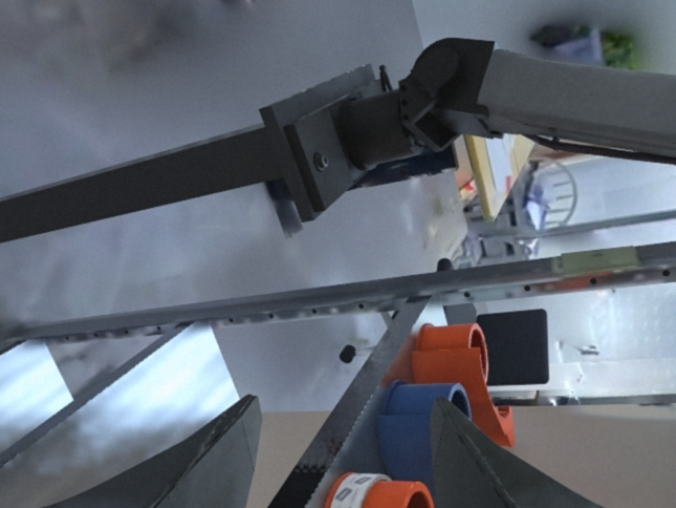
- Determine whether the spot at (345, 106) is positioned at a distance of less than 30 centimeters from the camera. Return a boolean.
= false
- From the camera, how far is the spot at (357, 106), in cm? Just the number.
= 49.2
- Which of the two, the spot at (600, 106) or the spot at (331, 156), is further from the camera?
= spot at (331, 156)
